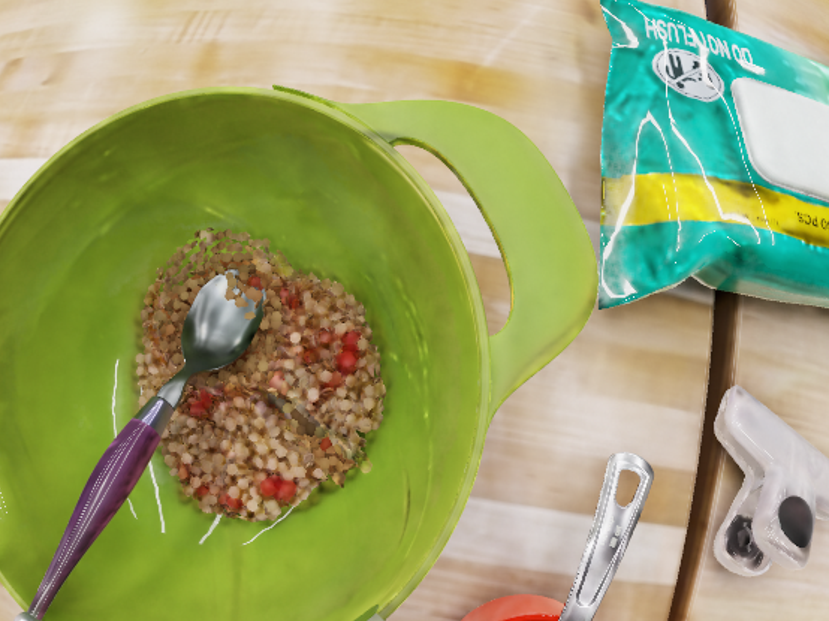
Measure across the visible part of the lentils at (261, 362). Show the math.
Actual span ~ 11.2 cm
Edges: (246, 520), (273, 253)
Apparent span = sqrt((273 - 246)**2 + (520 - 253)**2) = 268 px
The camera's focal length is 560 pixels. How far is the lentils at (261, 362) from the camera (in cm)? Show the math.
Depth = focal length * actual span / apparent span = 560 * 11.2 / 268 = 23.4 cm
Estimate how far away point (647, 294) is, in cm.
21.0
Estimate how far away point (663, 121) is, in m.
0.206
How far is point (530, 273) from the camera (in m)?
0.152
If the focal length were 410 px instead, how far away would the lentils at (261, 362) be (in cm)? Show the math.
Depth = focal length * actual span / apparent span = 410 * 11.2 / 268 = 17.1 cm
